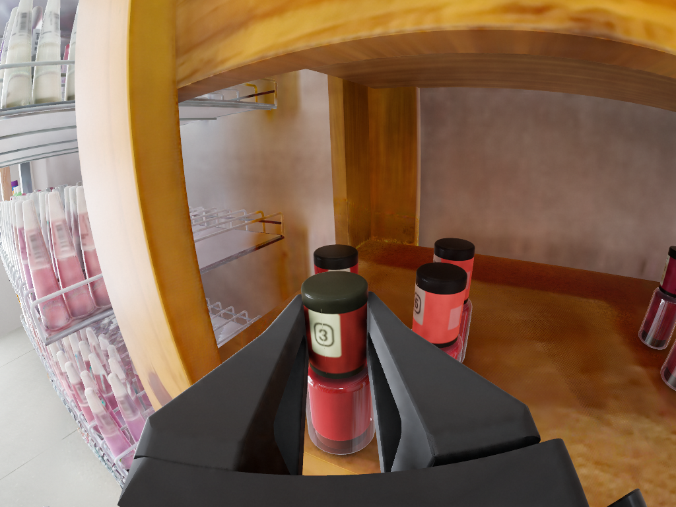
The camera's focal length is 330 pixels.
Query: The dark red polish bottle @ (653,332) — depth? In m, please.
Result: The dark red polish bottle @ (653,332) is at a depth of 0.155 m.
Query: In this picture, how far from the camera is the point at (522,337)? In m, please.
Result: The camera depth at the point at (522,337) is 0.199 m.
Query: Estimate the distance from the camera to the point at (304,473). In m, please.
Result: Seen from the camera, the point at (304,473) lies at a depth of 0.138 m.
Query: Does the camera see the point at (556,300) at a greater distance than the point at (212,230)? (yes/no)
Result: no
Query: Assess if the point at (342,214) is at a larger distance from the camera than the point at (277,395). (yes/no)
Result: yes
